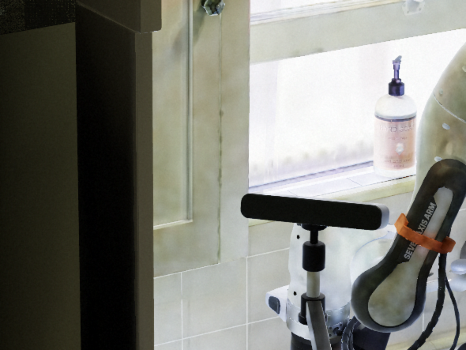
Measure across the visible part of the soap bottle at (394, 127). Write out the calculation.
Actual size ≈ 12.7 cm
Endpoints: (393, 177), (396, 96)
Size in pixels = √((396 − 393)² + (177 − 96)²) = 81 px
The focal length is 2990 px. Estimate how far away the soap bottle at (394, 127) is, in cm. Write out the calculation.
Depth = focal length × actual size ÷ size in pixels = 2990 × 12.7 ÷ 81 = 468.8 cm
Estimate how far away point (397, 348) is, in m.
4.774
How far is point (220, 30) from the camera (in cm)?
401.6
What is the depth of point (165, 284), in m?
4.510
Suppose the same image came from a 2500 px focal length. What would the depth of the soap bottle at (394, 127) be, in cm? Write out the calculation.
Depth = focal length × actual size ÷ size in pixels = 2500 × 12.7 ÷ 81 = 392.0 cm
